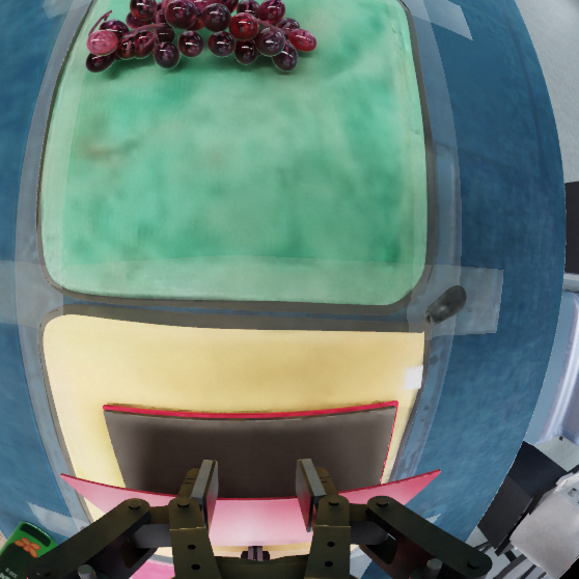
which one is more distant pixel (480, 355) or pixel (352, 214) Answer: Pixel (480, 355).
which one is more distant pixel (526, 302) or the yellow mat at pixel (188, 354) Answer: Pixel (526, 302).
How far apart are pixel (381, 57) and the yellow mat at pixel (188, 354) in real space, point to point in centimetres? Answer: 26.0 cm.
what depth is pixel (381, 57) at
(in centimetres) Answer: 17.4 cm.
